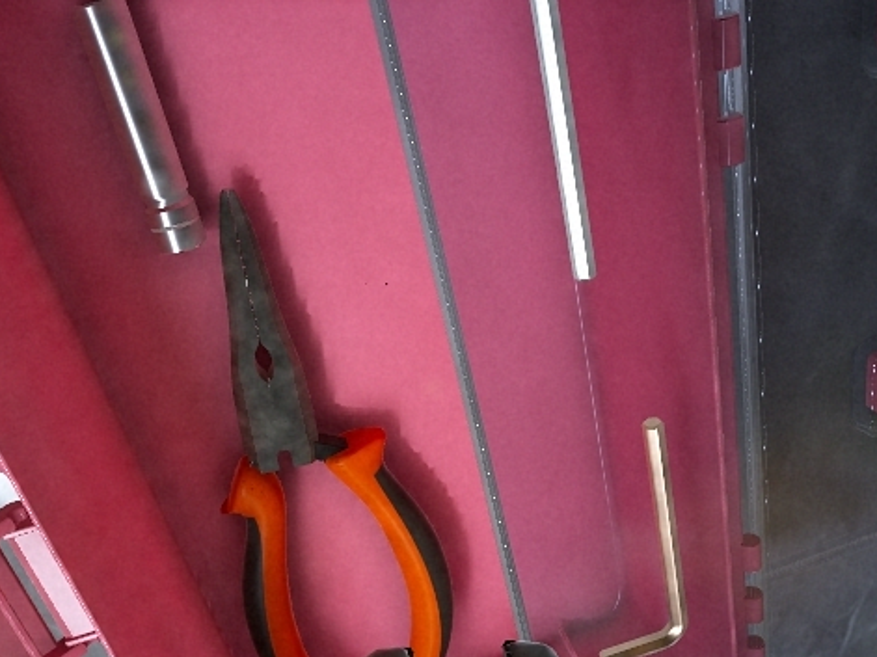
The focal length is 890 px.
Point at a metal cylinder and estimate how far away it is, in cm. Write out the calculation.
Position in the image: (157, 164)
Opposite edges: (117, 134), (165, 116)
Apparent size = sqrt((165 - 117)^2 + (134 - 116)^2) = 51 px
Physical size ≈ 1.1 cm
Depth = focal length * physical size / apparent size = 890 * 1.1 / 51 = 19.2 cm
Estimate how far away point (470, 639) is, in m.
0.313
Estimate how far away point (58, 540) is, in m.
0.187
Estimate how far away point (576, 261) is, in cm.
17.1
